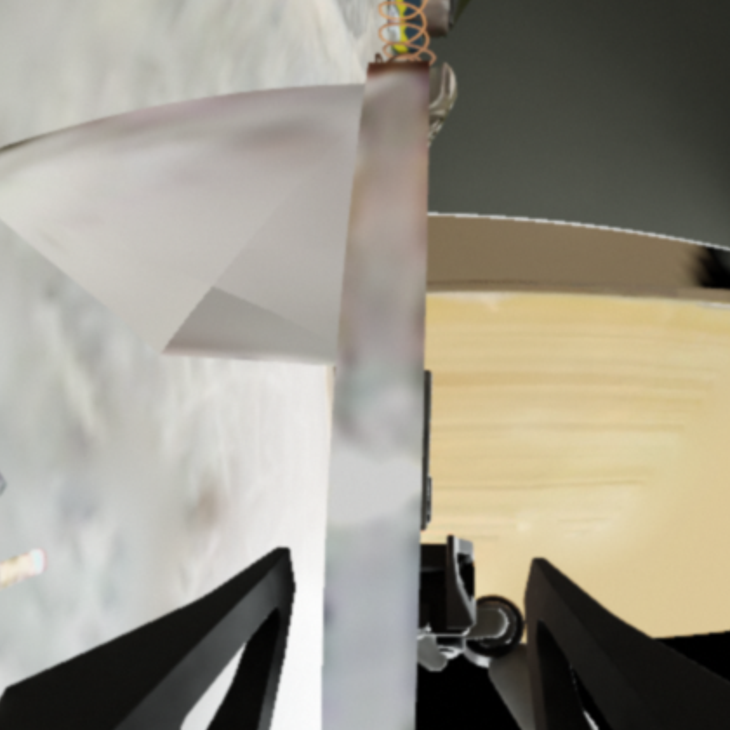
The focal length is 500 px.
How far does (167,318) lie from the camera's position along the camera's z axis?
31.1cm

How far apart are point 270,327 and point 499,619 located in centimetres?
32.0

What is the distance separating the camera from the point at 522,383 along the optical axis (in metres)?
0.971

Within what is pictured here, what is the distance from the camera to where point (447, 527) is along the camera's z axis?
44.84 inches

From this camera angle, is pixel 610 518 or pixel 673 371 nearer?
pixel 673 371

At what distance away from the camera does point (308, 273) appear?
0.802 ft

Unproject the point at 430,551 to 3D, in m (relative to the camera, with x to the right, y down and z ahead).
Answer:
(0.048, 0.140, 0.356)

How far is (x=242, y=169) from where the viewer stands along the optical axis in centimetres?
17.2

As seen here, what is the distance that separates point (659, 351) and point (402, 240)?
968mm

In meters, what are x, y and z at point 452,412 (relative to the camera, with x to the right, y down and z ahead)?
(0.179, 0.097, 1.012)

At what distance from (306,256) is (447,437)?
0.855 meters

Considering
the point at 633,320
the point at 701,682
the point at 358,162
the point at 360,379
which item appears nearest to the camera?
the point at 701,682

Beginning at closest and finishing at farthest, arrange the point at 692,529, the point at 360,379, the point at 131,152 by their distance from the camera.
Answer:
the point at 360,379, the point at 131,152, the point at 692,529

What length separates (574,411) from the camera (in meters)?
0.970

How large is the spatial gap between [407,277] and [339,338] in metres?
0.023

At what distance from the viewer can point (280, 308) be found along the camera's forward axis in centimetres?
28.6

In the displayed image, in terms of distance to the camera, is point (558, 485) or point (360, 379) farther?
point (558, 485)

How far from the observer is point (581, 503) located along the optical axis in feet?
3.423

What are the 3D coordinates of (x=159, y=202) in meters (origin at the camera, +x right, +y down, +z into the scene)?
(-0.085, -0.069, 0.192)

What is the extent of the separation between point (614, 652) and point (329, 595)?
6.3cm

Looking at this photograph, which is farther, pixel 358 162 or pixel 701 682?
pixel 358 162

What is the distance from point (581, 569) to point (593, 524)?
162 mm

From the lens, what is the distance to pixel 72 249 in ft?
0.744
